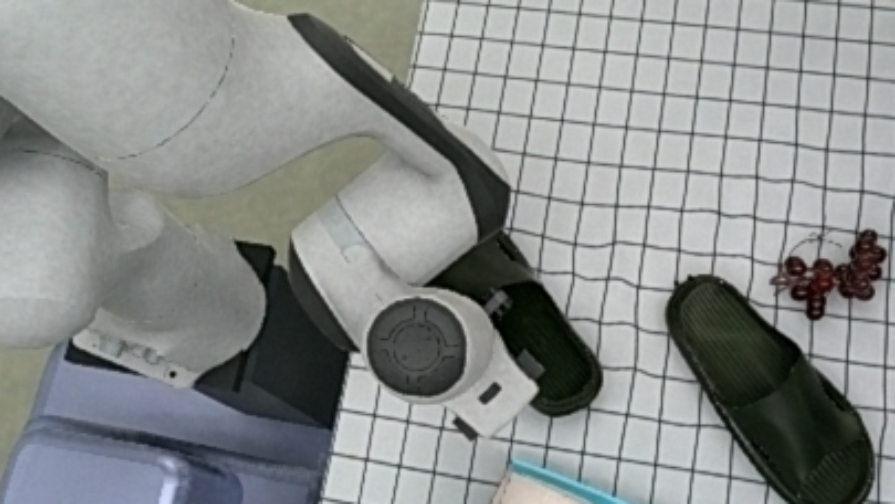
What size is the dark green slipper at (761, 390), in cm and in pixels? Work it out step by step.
Actual size ≈ 28.0 cm
Endpoints: (671, 292), (863, 503)
Size in the image = √((863 - 671)² + (503 - 292)²) = 285 px
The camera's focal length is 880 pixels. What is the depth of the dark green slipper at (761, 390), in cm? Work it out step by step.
Depth = focal length × actual size / size in the image = 880 × 28.0 / 285 = 86.5 cm
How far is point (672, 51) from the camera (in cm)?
104.2
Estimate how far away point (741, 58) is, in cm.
103.1
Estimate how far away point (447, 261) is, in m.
0.662
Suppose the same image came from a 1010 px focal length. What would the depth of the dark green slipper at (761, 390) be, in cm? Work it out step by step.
Depth = focal length × actual size / size in the image = 1010 × 28.0 / 285 = 99.2 cm
